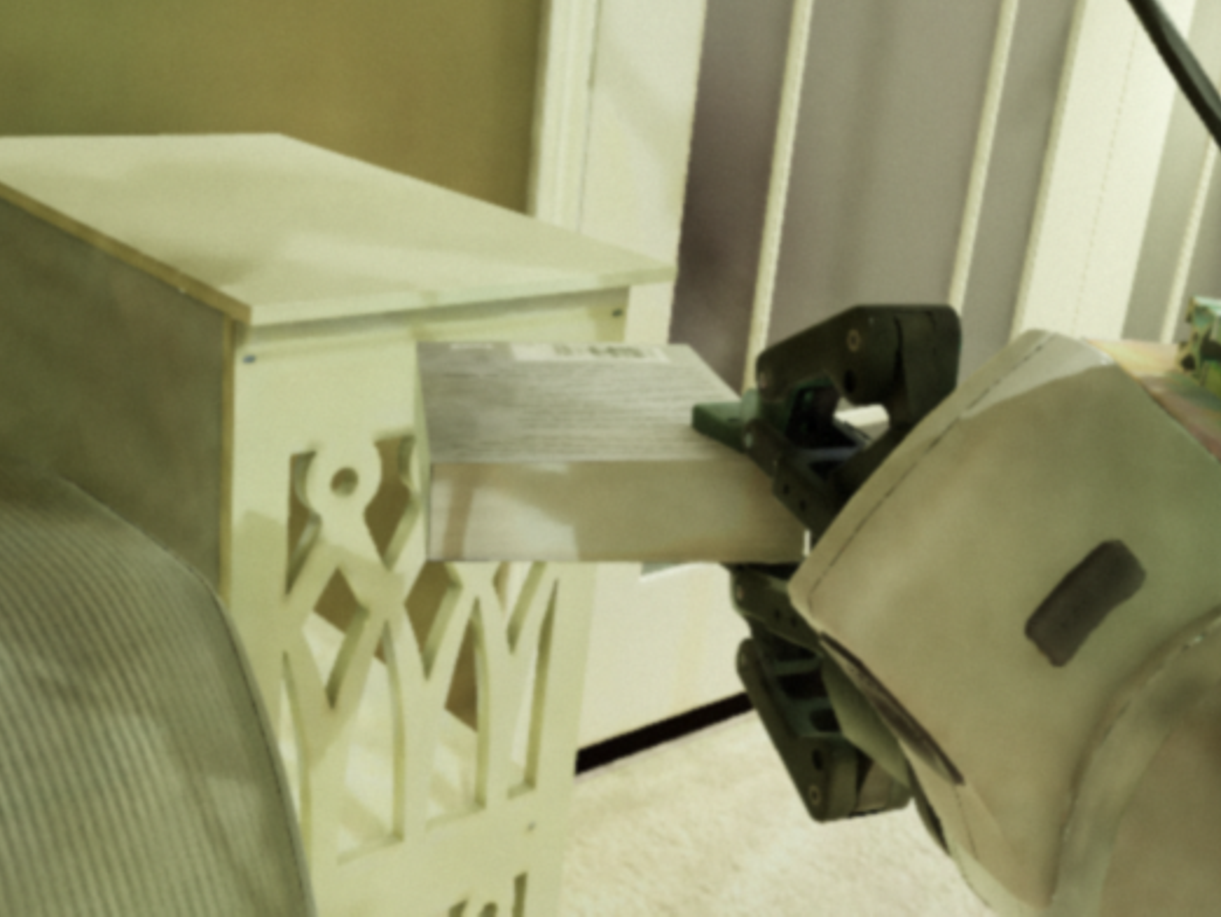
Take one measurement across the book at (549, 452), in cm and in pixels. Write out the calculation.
Actual span: about 9.2 cm
Edge pixels: (416, 452), (739, 452)
Span in pixels = 739 - 416 = 323 px
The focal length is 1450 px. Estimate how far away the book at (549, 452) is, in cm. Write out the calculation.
Distance = focal length * actual span / span in pixels = 1450 * 9.2 / 323 = 41.3 cm
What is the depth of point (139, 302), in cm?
70.1
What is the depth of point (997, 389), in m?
0.234
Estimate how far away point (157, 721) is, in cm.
52.1
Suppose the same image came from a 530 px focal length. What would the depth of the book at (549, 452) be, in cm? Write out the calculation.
Distance = focal length * actual span / span in pixels = 530 * 9.2 / 323 = 15.1 cm
